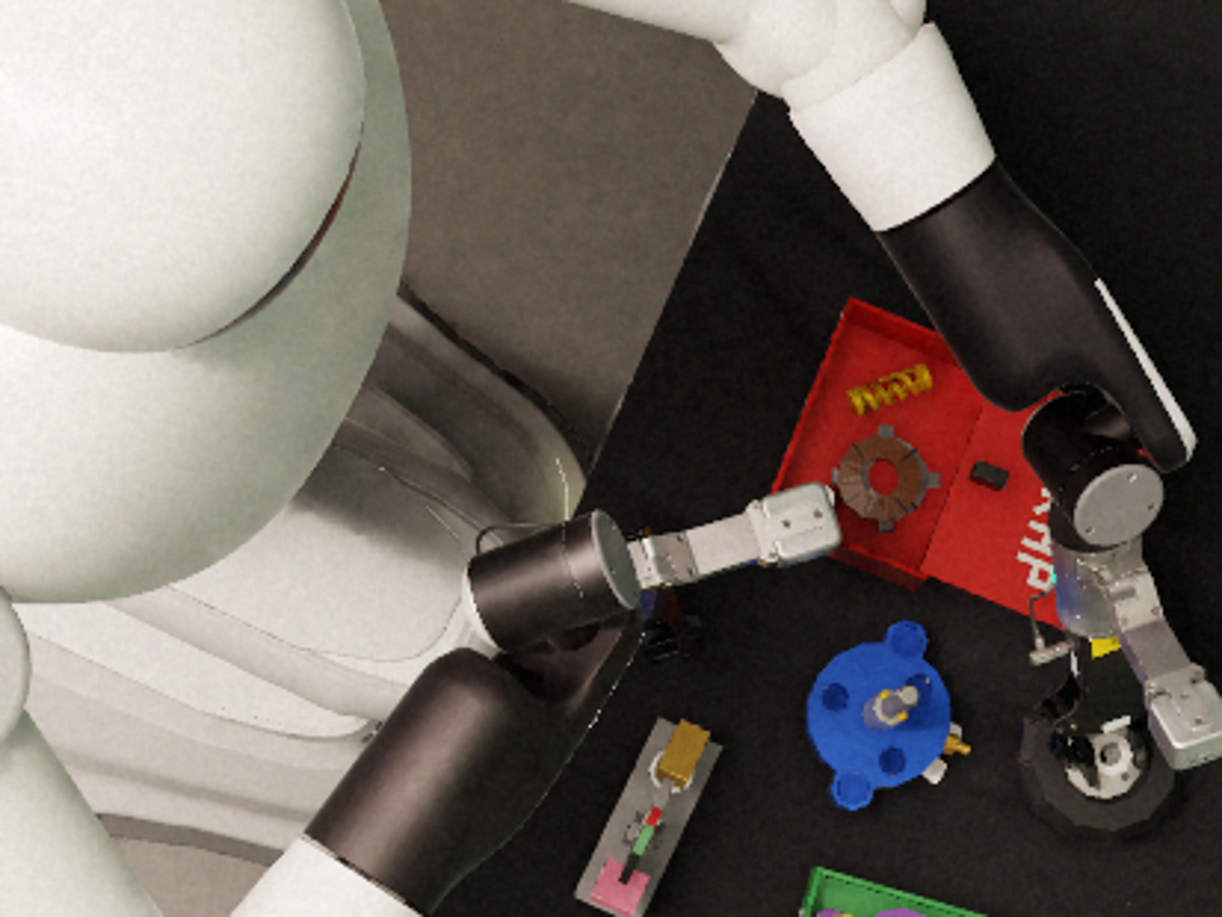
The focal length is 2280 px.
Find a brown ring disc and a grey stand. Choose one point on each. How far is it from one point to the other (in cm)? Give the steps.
Brown ring disc: at (877, 513), depth ~ 157.6 cm
Grey stand: at (613, 891), depth ~ 143.8 cm
Difference across the image ~ 29.8 cm
Depth difference = 157.6 - 143.8 = 13.8 cm
Distance = sqrt(difference across the image**2 + depth difference**2) = sqrt(29.8**2 + 13.8**2) = 32.8 cm
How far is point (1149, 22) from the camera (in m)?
1.673
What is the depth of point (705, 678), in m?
1.568
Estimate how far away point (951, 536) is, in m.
1.554
